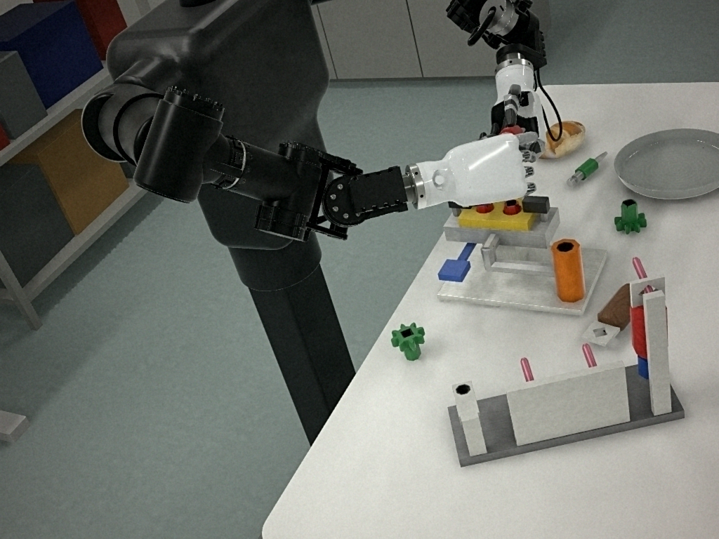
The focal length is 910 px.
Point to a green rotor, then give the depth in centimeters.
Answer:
(409, 344), 121.2 centimeters

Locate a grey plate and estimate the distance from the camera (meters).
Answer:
(687,172), 1.420 meters

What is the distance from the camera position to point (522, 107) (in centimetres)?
128.8

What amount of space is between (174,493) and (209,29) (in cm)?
133.4

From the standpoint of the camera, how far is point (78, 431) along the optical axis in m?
2.458

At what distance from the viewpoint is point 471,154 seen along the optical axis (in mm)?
1109

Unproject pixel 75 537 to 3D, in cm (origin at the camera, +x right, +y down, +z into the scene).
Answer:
(-67.3, 63.5, 214.9)

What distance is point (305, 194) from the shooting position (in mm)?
1031

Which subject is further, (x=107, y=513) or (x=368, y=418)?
(x=107, y=513)

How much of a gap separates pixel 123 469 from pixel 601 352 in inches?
59.37

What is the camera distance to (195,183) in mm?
943

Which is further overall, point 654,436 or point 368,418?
point 368,418

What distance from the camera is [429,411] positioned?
1152mm

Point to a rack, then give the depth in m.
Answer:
[482,433], 1.038 m

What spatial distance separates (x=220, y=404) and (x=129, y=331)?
1.739 feet

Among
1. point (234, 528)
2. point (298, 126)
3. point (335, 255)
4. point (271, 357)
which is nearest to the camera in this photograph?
point (298, 126)

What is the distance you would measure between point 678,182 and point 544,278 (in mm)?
296

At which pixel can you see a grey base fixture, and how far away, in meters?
[521,281], 1.300 meters

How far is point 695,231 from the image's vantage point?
1.314 m

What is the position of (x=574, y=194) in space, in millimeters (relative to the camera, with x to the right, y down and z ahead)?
(348, -121, 1464)

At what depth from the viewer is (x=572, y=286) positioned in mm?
1220
